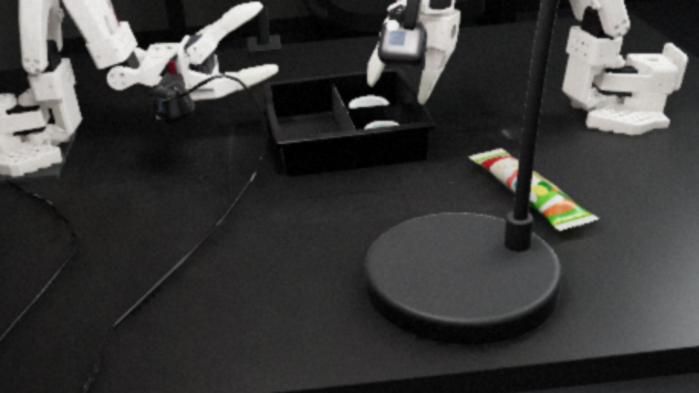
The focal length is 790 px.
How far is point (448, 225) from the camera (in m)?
0.70
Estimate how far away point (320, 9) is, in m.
2.38
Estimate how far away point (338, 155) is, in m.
0.84
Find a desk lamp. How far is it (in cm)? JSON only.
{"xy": [407, 274], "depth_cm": 64.5}
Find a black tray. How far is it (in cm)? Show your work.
Position in the image: (314, 132)
Opposite edges: (270, 131), (427, 112)
Size in the image = √((427 - 270)² + (131 - 112)²) = 158 px
Actual size ≈ 17.2 cm
Depth = focal length · actual size / size in the image = 790 · 17.2 / 158 = 86.0 cm
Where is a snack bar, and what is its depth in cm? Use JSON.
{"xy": [545, 196], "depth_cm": 73.4}
